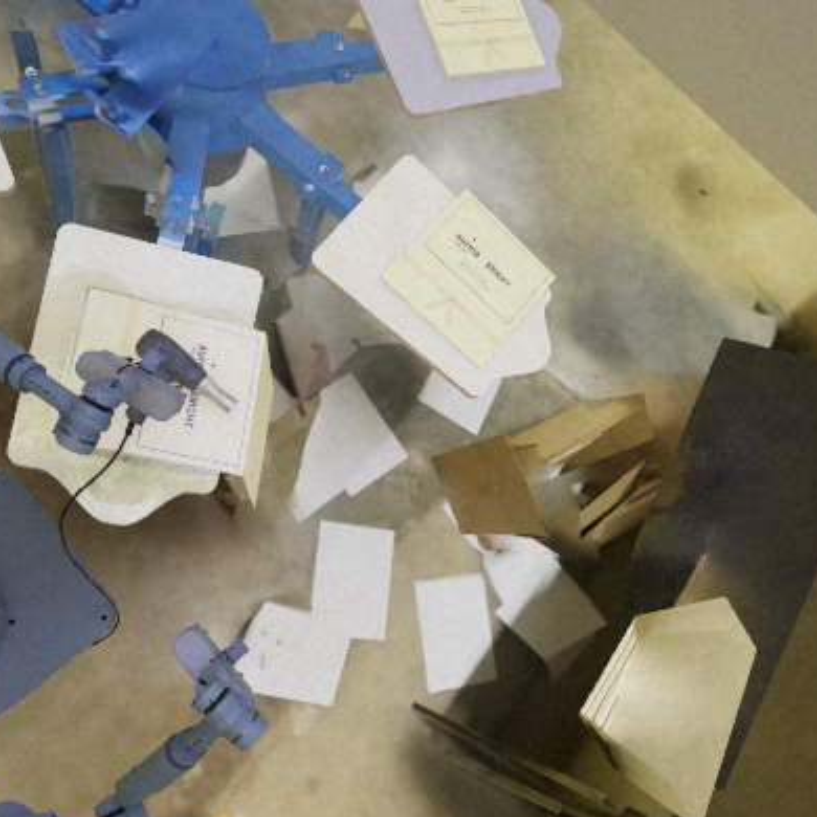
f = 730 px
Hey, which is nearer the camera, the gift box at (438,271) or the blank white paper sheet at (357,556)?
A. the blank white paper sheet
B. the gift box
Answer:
B
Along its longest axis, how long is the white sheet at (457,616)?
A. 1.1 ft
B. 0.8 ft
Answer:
A
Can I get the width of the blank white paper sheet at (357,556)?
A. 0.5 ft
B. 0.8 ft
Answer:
B
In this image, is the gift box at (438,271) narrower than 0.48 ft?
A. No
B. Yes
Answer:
A
